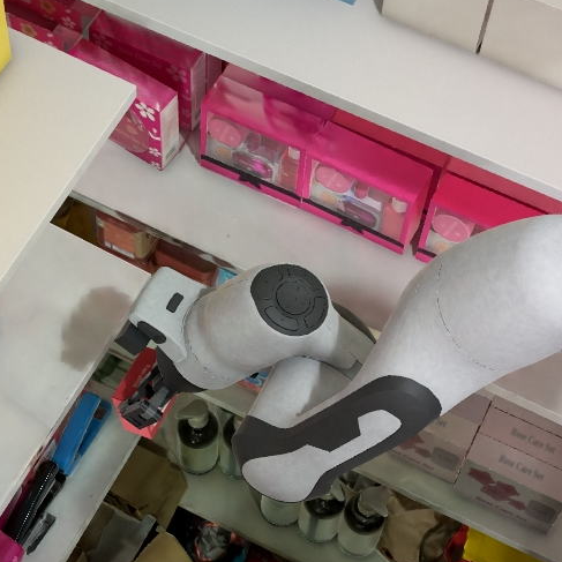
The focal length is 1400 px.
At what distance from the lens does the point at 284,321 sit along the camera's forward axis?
3.986ft

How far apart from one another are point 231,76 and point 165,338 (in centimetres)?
40.7

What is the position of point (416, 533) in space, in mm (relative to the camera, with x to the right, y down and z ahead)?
(212, 396, 2181)

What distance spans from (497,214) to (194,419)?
82.8cm

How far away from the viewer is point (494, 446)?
5.887 ft

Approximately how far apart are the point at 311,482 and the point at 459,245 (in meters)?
0.277

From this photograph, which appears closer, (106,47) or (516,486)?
(106,47)

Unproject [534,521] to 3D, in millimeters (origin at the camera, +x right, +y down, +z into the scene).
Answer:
(335, 317, 1838)

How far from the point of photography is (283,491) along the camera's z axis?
124.3 centimetres

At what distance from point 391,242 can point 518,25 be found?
398mm

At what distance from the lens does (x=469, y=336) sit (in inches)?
41.42

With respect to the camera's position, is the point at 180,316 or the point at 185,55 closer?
the point at 180,316

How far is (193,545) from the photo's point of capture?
2.494 m

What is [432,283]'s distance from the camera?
1082 mm

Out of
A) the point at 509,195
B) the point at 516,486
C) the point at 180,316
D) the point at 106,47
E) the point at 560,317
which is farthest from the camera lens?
the point at 516,486

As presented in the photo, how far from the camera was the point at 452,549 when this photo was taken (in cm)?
211.9

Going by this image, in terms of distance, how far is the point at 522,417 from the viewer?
1.817 meters
